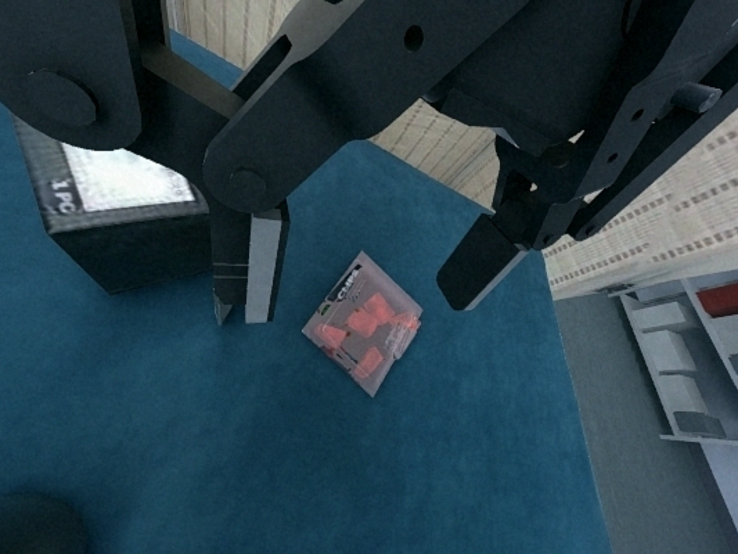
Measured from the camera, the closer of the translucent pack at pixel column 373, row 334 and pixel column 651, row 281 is the translucent pack at pixel column 373, row 334.
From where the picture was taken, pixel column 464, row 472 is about 0.29 m away.
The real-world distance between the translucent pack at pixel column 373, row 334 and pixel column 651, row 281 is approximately 0.57 m.
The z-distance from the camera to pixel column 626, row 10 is 0.04 m.
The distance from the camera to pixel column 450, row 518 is 0.26 m.
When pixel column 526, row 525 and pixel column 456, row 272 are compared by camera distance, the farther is pixel column 526, row 525.
